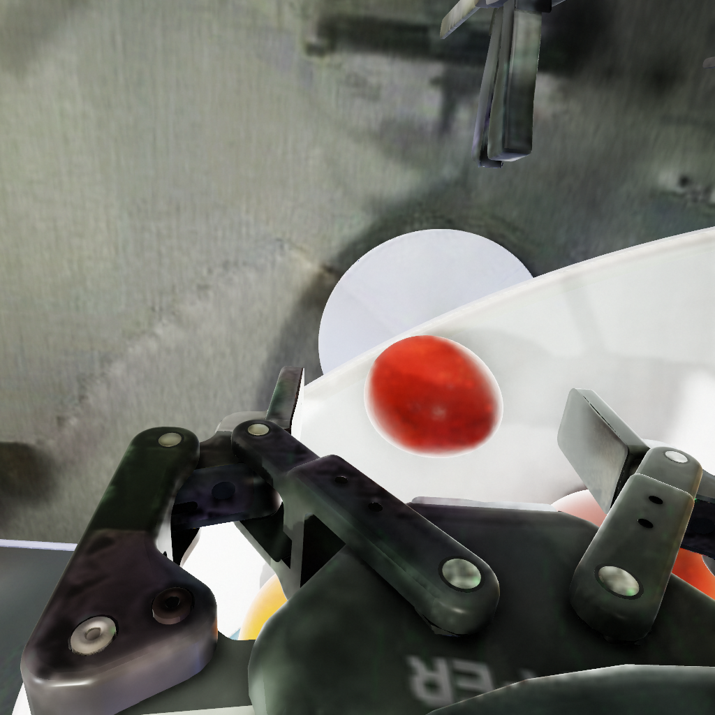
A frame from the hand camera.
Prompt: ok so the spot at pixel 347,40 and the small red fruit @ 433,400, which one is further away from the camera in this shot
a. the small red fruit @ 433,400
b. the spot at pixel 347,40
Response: b.

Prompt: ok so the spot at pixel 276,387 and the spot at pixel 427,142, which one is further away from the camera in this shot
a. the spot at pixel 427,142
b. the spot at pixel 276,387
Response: a.

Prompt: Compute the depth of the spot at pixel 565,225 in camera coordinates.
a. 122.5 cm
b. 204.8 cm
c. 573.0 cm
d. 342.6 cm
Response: a.

